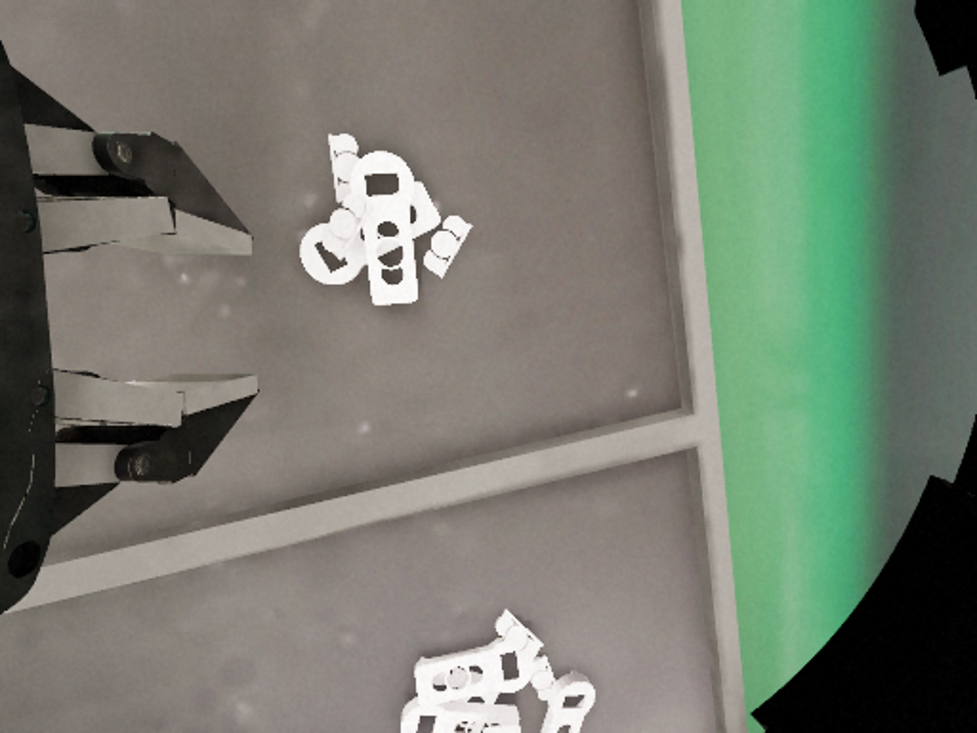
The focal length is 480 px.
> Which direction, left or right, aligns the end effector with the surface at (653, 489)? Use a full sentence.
In the photo, the surface at (653, 489) is found to the right of the gripper.
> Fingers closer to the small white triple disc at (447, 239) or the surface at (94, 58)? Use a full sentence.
Given the surface at (94, 58) and the small white triple disc at (447, 239), the closer one to the gripper is the small white triple disc at (447, 239).
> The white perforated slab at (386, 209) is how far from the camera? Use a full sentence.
The depth of the white perforated slab at (386, 209) is 18.9 centimetres.
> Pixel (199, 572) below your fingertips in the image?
Yes.
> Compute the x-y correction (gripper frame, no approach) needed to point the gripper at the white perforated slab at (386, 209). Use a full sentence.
Lining the jaws up with the white perforated slab at (386, 209) requires a translation of 4.8 centimetres to the right and 4.2 centimetres up.
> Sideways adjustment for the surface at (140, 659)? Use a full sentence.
Lining my fingers up with the surface at (140, 659) takes a sideways move of 7.2 centimetres to the left.
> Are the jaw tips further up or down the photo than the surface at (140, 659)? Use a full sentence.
In the photo, the jaw tips appear further up.
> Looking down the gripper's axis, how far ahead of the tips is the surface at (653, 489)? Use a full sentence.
The along-axis distance from the fingertips to the surface at (653, 489) works out to 8.2 centimetres.
